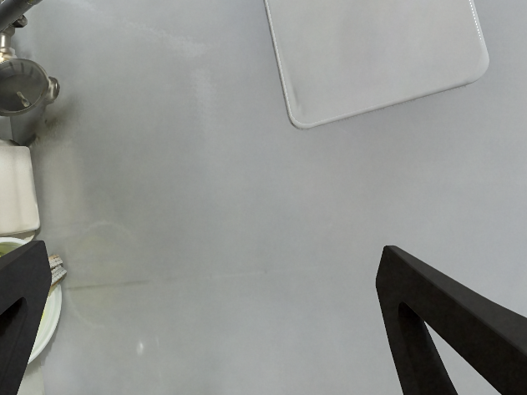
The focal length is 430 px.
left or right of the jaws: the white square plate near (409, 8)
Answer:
Right.
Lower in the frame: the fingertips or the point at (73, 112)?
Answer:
The fingertips.
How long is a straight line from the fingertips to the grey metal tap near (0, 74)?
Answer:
38.6 centimeters.
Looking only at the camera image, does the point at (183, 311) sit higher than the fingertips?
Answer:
No.
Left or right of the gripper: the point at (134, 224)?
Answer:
Left.
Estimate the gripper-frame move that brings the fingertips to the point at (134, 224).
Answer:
Left: 8.6 centimeters, down: 17.5 centimeters, forward: 24.7 centimeters.
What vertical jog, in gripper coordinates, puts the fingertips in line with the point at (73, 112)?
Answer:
Down: 9.8 centimeters.
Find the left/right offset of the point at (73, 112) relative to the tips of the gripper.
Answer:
Left: 16.3 centimeters.
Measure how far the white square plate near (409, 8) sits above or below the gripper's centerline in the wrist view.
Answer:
Up: 3.3 centimeters.
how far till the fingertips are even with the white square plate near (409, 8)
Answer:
20.1 centimeters.
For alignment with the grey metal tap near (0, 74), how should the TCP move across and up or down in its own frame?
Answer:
Left: 21.6 centimeters, down: 4.7 centimeters.
